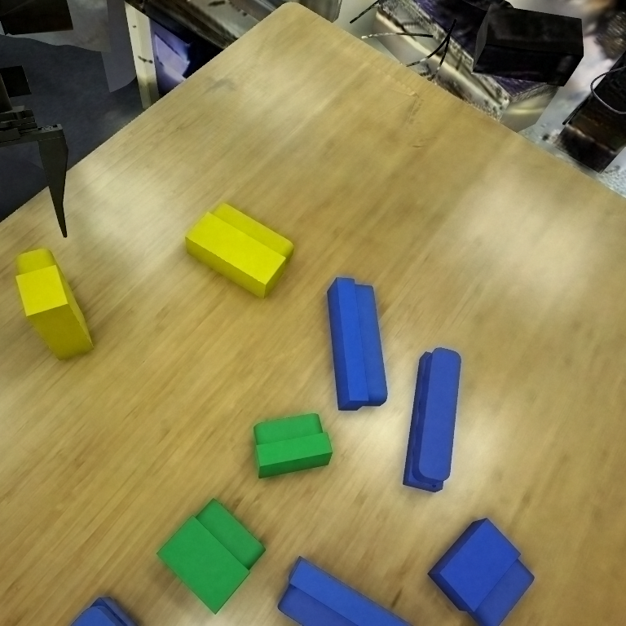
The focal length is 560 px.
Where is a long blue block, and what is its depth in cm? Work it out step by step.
Location: (438, 431)
Edges: (424, 489), (443, 348)
Apparent size = √((443 − 424)² + (489 − 348)²) = 142 px
Real size ≈ 13.0 cm
Depth = focal length × real size ÷ apparent size = 560 × 13.0 ÷ 142 = 51.3 cm
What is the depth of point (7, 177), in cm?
67.9
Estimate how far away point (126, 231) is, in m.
0.583
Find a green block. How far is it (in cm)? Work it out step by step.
Location: (217, 541)
Edges: (182, 525), (241, 582)
Apparent size = √((241 − 182)² + (582 − 525)²) = 82 px
Real size ≈ 6.3 cm
Depth = focal length × real size ÷ apparent size = 560 × 6.3 ÷ 82 = 43.0 cm
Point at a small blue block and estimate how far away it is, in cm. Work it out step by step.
Location: (485, 592)
Edges: (456, 606), (511, 544)
Apparent size = √((511 − 456)² + (606 − 544)²) = 83 px
Real size ≈ 6.9 cm
Depth = focal length × real size ÷ apparent size = 560 × 6.9 ÷ 83 = 46.6 cm
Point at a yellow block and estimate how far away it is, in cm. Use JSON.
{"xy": [50, 286], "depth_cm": 44.1}
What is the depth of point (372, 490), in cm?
50.0
